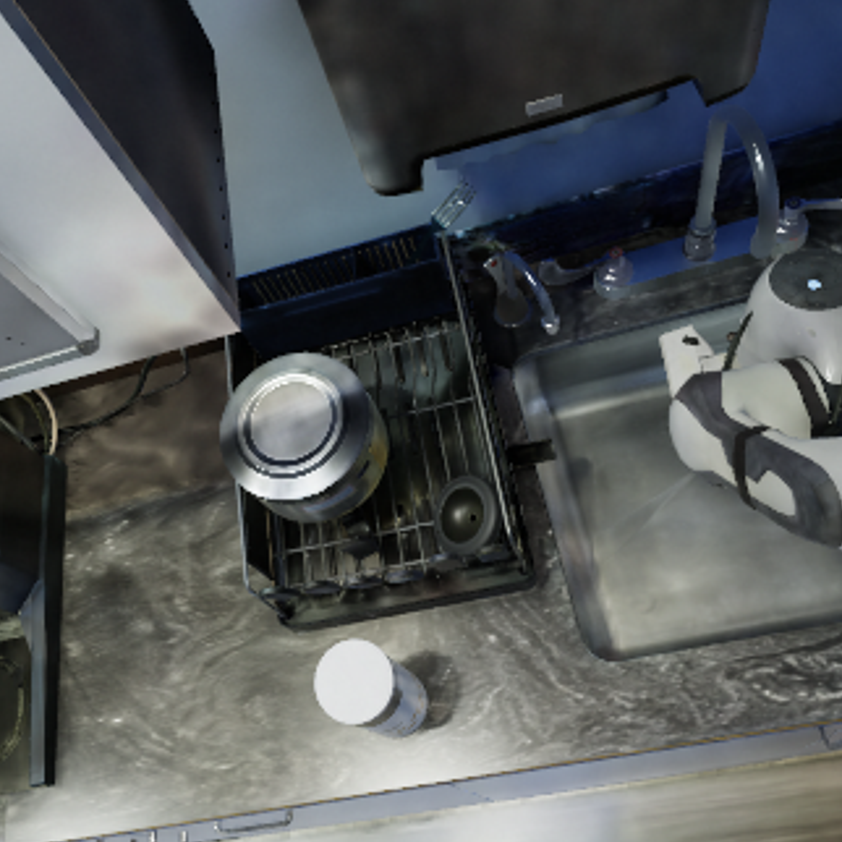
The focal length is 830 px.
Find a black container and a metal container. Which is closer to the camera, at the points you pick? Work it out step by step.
Black container: at (346, 302), depth ≈ 99.8 cm
Metal container: at (322, 469), depth ≈ 82.4 cm
Depths: 82.4 < 99.8
Closer: metal container
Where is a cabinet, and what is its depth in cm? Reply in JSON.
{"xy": [103, 32], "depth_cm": 50.3}
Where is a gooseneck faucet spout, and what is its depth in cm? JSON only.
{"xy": [702, 223], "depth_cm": 97.1}
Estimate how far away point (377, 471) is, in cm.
88.2
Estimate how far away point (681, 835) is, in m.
1.510
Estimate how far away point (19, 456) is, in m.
1.110
